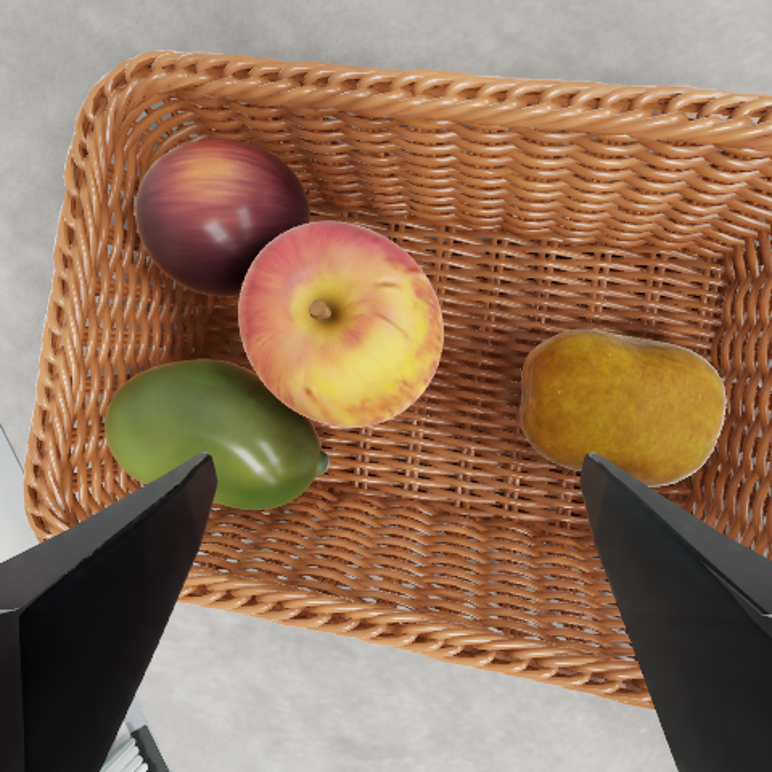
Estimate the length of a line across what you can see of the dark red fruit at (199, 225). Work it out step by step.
True size ≈ 6.1 cm
Edges: (159, 267), (271, 153)
Apparent size = √((271 − 159)² + (267 − 153)²) = 160 px
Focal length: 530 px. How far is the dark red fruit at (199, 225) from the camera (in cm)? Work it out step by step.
Depth = focal length × true size ÷ apparent size = 530 × 6.1 ÷ 160 = 20.2 cm
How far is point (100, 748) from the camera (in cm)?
9.0
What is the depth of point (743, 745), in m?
0.076
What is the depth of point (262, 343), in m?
0.169
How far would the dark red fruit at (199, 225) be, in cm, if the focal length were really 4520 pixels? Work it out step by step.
Depth = focal length × true size ÷ apparent size = 4520 × 6.1 ÷ 160 = 172.3 cm
